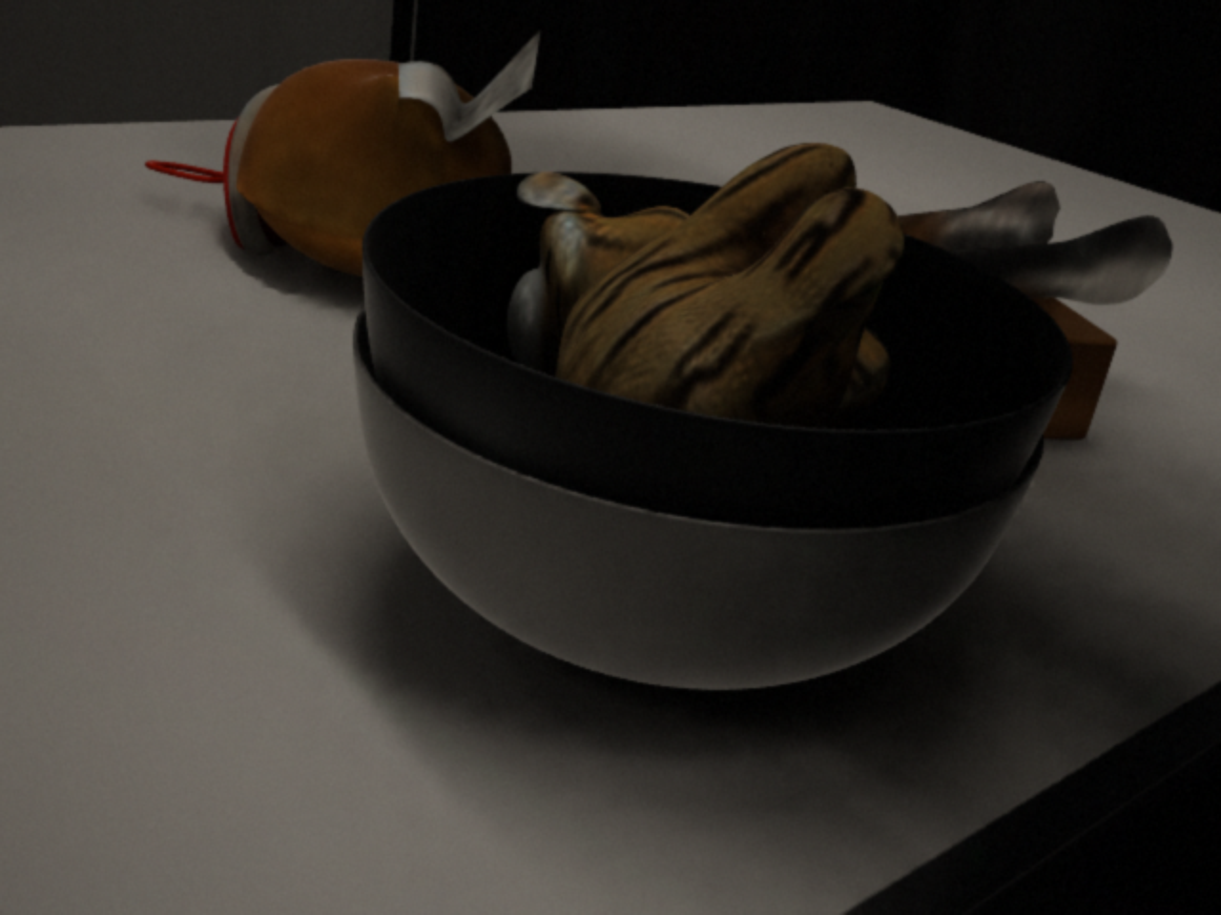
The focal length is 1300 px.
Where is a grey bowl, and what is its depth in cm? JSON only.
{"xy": [750, 591], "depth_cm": 26.3}
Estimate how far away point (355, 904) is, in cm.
24.5
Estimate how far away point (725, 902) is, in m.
0.258
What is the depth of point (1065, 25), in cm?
117.3
